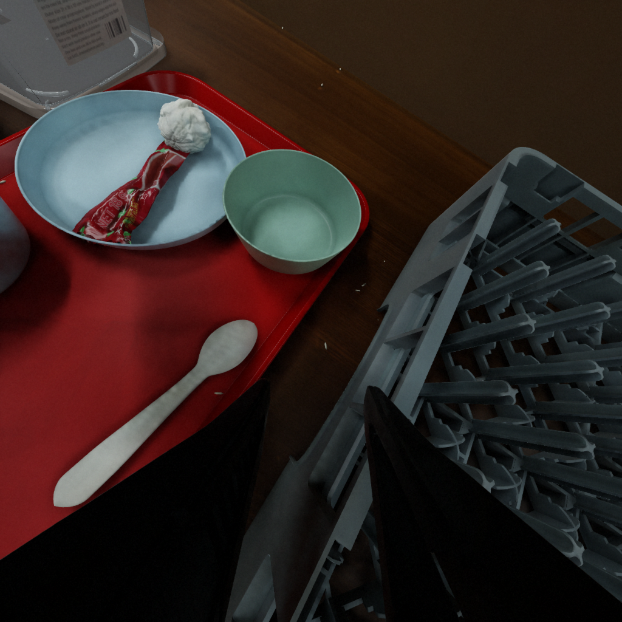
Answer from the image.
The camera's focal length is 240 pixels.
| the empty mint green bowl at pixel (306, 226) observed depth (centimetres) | 25.4 |
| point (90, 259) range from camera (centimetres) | 20.3 |
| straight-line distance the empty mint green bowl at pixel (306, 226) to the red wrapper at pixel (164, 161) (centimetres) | 14.9 |
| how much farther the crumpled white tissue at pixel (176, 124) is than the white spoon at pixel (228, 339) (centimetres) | 3.7 |
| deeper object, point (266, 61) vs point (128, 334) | point (266, 61) |
